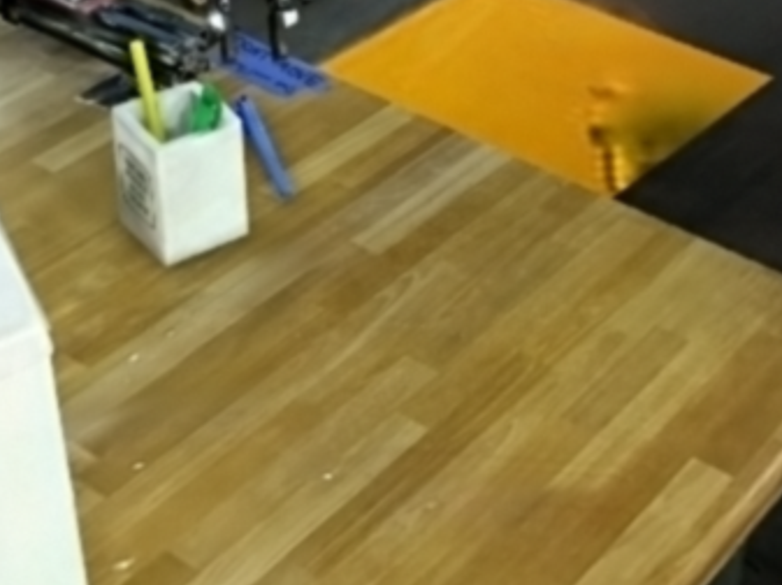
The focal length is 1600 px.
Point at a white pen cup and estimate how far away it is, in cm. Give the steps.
Location: (205, 179)
Edge pixels: (174, 86), (187, 257)
Apparent size = sqrt((187 - 174)**2 + (257 - 86)**2) = 171 px
Physical size ~ 12.0 cm
Depth = focal length * physical size / apparent size = 1600 * 12.0 / 171 = 112.3 cm
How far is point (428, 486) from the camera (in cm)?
93.2
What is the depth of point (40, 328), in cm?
58.7
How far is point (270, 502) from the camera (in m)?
0.92
